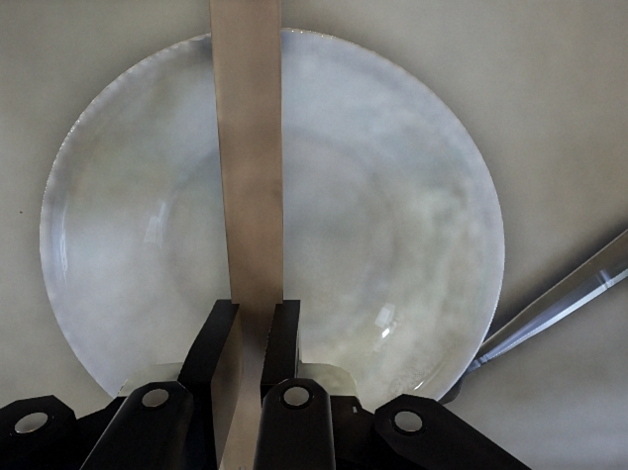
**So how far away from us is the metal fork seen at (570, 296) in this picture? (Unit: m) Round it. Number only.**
0.15

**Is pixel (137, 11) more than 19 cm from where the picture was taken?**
no

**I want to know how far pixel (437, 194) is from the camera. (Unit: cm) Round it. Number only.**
13

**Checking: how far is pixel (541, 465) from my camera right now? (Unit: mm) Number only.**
189

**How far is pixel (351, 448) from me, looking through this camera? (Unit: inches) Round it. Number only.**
3

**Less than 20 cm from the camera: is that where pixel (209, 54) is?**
yes

